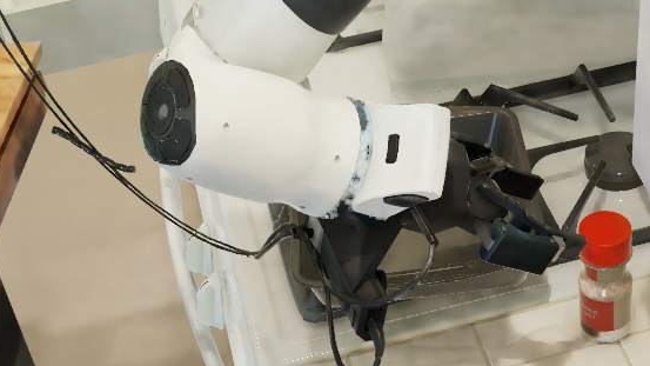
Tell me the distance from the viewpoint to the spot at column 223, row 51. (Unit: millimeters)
I'd estimate 986 mm.
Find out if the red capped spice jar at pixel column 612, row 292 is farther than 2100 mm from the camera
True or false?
false
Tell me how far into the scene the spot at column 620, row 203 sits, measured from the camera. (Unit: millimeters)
Its depth is about 1373 mm.
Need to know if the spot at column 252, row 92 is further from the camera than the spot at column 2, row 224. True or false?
false
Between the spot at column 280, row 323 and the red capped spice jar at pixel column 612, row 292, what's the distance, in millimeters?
Roughly 300 mm in a straight line.
